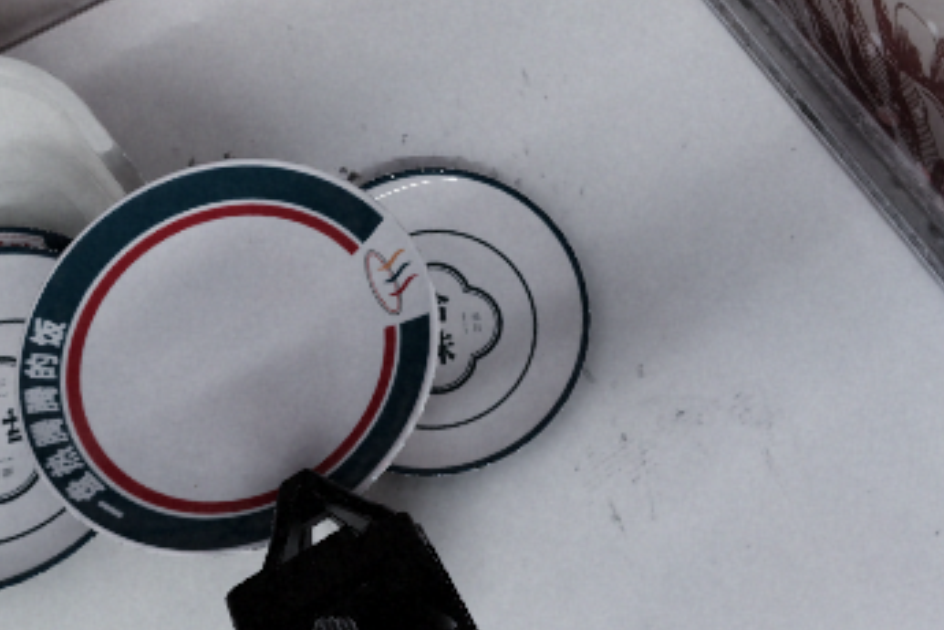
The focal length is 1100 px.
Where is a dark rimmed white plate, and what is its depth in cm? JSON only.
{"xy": [313, 310], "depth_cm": 50.3}
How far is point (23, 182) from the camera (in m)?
0.637
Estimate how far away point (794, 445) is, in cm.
64.8
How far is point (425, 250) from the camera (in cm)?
65.4
